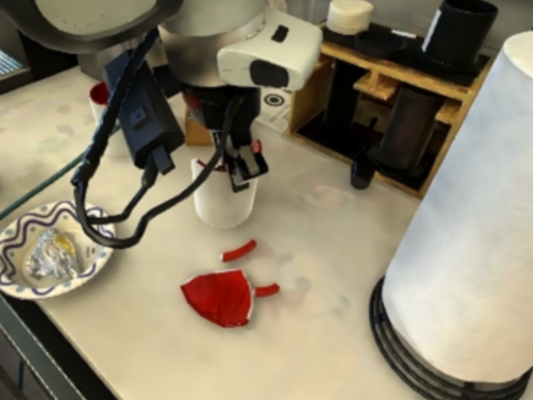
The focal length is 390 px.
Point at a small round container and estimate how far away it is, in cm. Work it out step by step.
Position in the image: (346, 12)
Edge pixels: (328, 12), (369, 20)
Apparent size = sqrt((369 - 328)^2 + (20 - 12)^2) = 42 px
True size ≈ 6.1 cm
Depth = focal length * true size / apparent size = 390 * 6.1 / 42 = 56.6 cm
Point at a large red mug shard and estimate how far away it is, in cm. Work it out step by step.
Position in the image: (229, 300)
Edge pixels: (190, 304), (253, 295)
Apparent size = sqrt((253 - 190)^2 + (304 - 295)^2) = 64 px
True size ≈ 7.6 cm
Depth = focal length * true size / apparent size = 390 * 7.6 / 64 = 46.3 cm
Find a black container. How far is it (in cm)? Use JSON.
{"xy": [441, 48], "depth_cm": 51.1}
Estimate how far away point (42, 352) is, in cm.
47.2
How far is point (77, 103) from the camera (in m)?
0.79
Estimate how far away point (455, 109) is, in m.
0.54
